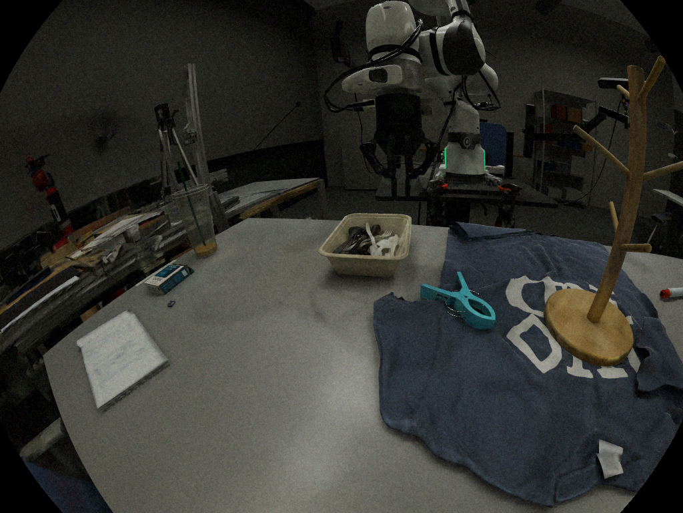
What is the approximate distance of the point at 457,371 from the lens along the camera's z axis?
24.5cm

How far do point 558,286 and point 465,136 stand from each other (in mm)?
585

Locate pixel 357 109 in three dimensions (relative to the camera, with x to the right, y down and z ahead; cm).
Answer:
(3.2, -29.0, 46.1)

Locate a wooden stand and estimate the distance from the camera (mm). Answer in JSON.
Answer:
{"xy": [598, 345], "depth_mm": 201}

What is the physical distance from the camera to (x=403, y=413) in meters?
0.207

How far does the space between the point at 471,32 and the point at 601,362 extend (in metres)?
0.508

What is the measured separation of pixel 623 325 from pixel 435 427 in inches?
13.06

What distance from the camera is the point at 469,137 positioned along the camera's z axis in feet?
2.356

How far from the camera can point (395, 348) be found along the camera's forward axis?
11.08 inches

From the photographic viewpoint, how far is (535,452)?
0.139 metres

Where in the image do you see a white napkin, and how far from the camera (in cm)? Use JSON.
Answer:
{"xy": [113, 374], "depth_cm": 24.4}

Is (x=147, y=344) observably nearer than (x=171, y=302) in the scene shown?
Yes

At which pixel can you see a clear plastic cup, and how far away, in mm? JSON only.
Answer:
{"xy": [192, 214], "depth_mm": 538}

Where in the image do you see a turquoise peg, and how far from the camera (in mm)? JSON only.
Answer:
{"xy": [479, 320], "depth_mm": 290}

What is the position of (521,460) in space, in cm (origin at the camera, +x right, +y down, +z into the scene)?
(15.5, 17.6, 13.7)

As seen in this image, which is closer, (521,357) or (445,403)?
(445,403)

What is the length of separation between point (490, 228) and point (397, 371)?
18.24 inches

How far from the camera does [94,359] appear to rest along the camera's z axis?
0.262 m

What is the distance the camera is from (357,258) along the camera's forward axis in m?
0.409

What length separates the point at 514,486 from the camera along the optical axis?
4.55 inches

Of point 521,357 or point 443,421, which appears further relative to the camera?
point 521,357
